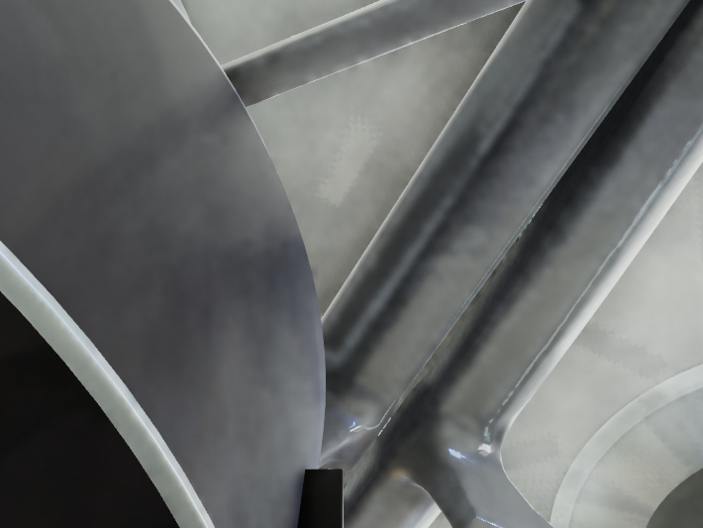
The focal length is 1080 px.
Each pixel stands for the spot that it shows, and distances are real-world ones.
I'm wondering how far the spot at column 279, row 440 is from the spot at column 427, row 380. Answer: Close to 11.1 centimeters.
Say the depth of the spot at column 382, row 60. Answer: I'd say 22.5 centimeters.
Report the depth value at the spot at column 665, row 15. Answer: Approximately 18.1 centimeters.
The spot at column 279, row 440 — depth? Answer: 11.7 centimeters from the camera.
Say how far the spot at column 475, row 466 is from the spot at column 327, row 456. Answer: 3.2 centimeters
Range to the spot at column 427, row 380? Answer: That's 22.5 centimeters.
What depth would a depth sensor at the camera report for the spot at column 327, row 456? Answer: Close to 21.2 centimeters.
